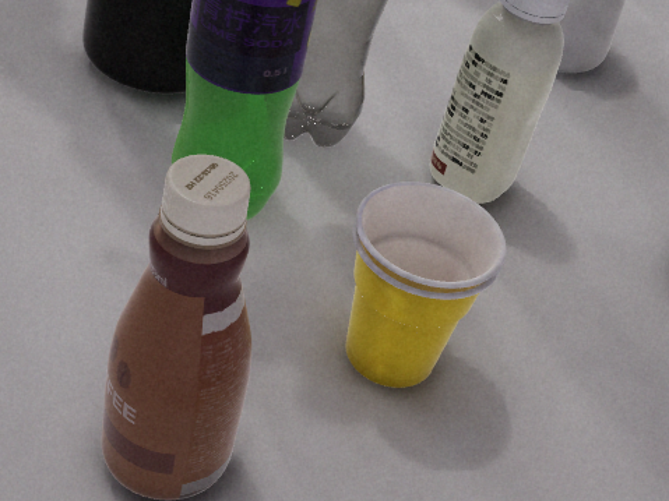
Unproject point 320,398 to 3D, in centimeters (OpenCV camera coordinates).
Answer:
(-0.7, 7.4, 55.7)

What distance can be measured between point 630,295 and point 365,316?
0.660 ft

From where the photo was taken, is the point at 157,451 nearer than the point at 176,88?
Yes

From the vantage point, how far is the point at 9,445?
1.648 feet

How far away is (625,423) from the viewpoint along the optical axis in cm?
58.5

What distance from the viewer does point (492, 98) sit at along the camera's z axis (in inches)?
25.34

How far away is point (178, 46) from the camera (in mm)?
692

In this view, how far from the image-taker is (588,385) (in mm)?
600

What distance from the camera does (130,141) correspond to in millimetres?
675

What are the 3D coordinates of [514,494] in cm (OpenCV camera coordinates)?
(8.8, 11.9, 53.6)

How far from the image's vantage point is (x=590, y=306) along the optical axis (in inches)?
25.54

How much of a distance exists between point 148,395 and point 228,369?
0.033 m

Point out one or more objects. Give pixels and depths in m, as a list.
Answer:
- nested yellow cup (460, 258): 0.565 m
- yellow paper cup (395, 341): 0.543 m
- brown coffee bottle (159, 409): 0.448 m
- white milk bottle (503, 77): 0.633 m

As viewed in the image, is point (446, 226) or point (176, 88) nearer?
point (446, 226)

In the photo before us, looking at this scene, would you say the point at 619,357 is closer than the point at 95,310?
No

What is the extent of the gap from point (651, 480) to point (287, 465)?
0.620ft

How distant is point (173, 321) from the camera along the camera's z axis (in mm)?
427

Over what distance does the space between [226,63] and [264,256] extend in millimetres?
118
